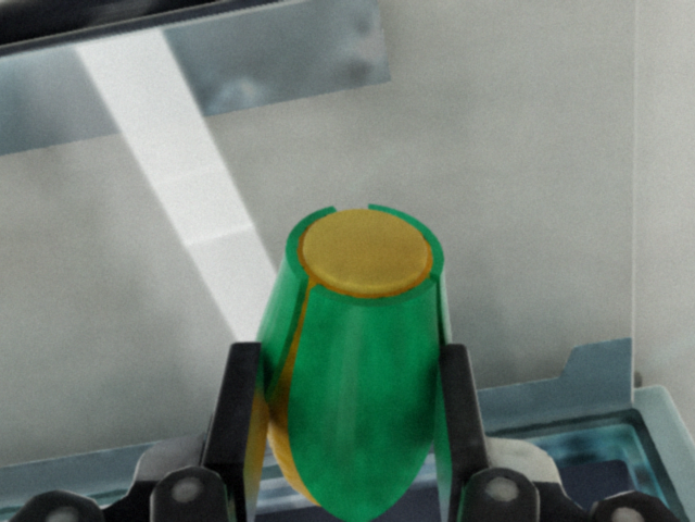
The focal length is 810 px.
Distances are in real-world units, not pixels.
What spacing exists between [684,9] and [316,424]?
6.12 inches

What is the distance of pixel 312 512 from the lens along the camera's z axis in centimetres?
27.7

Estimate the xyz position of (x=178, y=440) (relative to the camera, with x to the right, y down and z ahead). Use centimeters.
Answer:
(-3.0, 3.2, 14.6)

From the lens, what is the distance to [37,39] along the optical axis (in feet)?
0.607

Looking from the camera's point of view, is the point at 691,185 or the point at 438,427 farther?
the point at 691,185

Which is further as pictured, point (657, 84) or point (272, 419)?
point (657, 84)

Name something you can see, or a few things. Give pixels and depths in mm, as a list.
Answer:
- toy corn cob [330, 446]: 162 mm

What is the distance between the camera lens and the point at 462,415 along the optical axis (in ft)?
0.480

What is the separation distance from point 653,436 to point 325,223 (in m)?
0.140

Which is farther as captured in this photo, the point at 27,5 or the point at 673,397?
the point at 673,397

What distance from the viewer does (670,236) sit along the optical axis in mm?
263

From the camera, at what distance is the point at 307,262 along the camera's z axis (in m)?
0.153

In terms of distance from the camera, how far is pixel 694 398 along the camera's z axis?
30.1 cm

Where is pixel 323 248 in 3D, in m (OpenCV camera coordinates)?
(-0.005, -0.002, 0.155)

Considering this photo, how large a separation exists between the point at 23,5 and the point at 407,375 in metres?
0.131

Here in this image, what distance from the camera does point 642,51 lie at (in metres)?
0.229

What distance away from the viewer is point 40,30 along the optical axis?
0.655 ft
